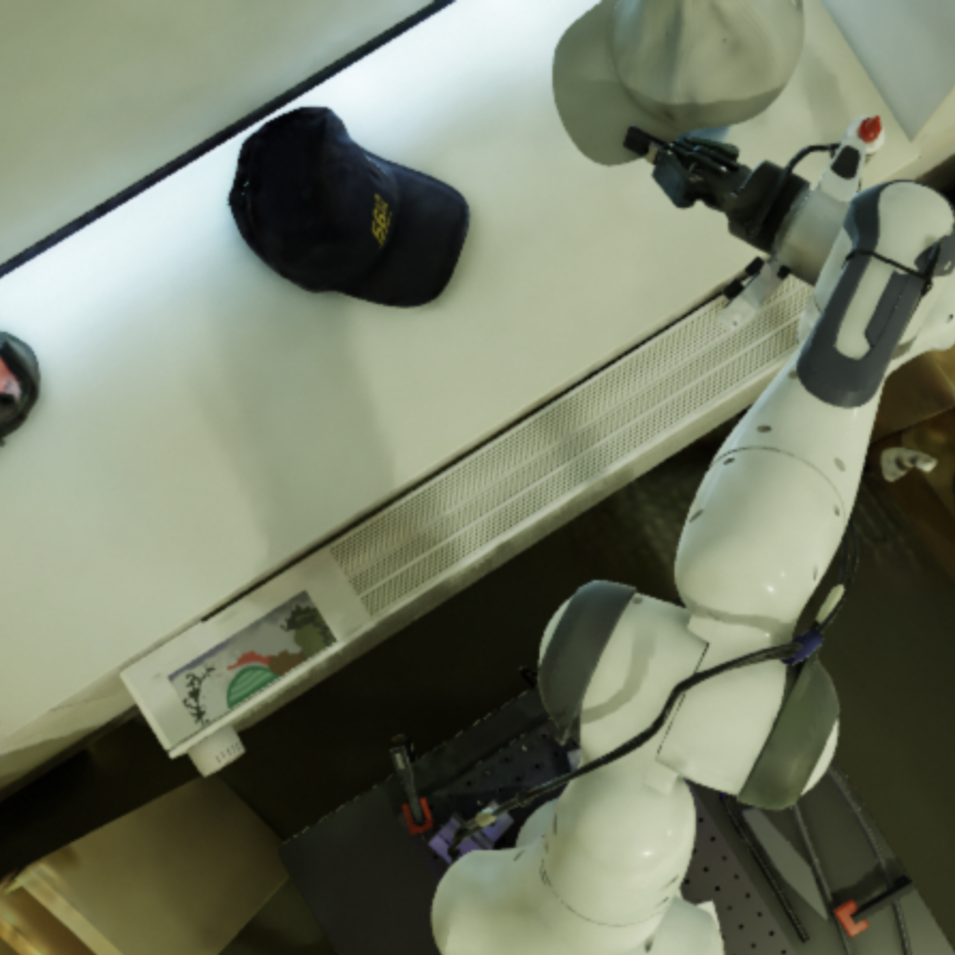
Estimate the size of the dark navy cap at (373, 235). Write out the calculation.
Physical size: about 27.9 cm
Edge pixels: (239, 150), (447, 282)
Size in pixels = sqrt((447 - 239)^2 + (282 - 150)^2) = 246 px
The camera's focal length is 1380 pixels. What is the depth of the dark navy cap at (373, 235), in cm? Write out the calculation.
Distance = focal length * physical size / size in pixels = 1380 * 27.9 / 246 = 156.5 cm
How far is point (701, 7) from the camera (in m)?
1.171
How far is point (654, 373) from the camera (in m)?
1.757
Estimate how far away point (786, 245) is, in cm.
123.2
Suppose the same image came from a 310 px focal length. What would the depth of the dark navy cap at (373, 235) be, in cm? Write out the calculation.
Distance = focal length * physical size / size in pixels = 310 * 27.9 / 246 = 35.2 cm
